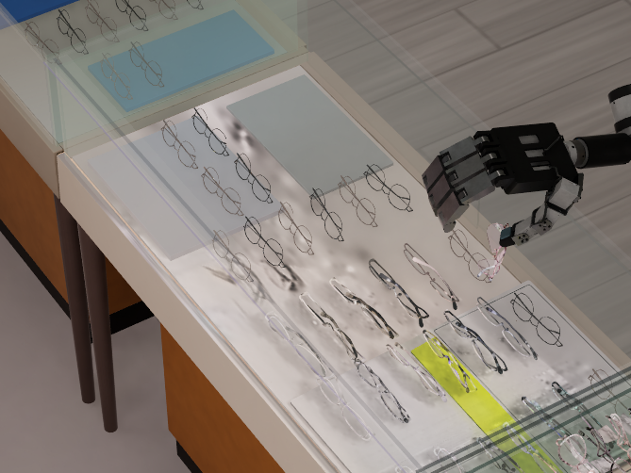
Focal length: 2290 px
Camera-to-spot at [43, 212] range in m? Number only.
4.66
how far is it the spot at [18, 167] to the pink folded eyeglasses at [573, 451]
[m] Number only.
1.78
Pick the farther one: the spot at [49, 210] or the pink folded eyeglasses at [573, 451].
spot at [49, 210]
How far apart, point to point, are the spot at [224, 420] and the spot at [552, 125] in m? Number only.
0.98
